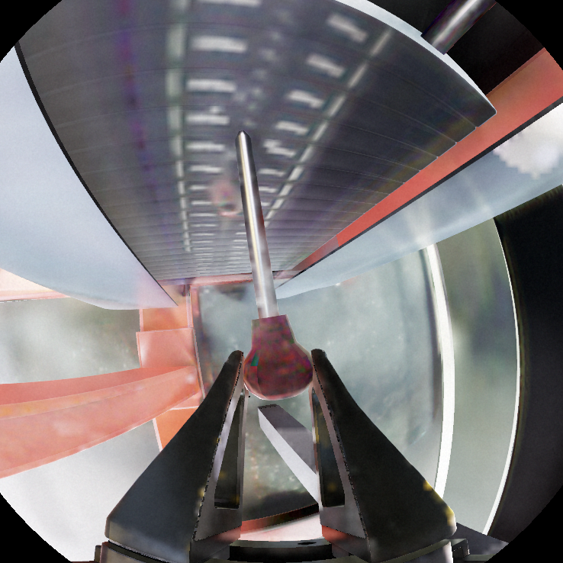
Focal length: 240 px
**Question:** As seen in the photo, which lies farther from the camera: point column 312, row 85 or point column 163, row 74?
**Answer:** Point column 312, row 85 sits farther back.

**Question:** Which is the more distant of point column 203, row 73 and point column 168, row 161?
**Answer:** Point column 168, row 161 is the more distant one.

**Question:** What's the additional depth of point column 356, row 119 compared with point column 258, row 77? Answer in millimeters.
**Answer:** 31 millimetres behind.

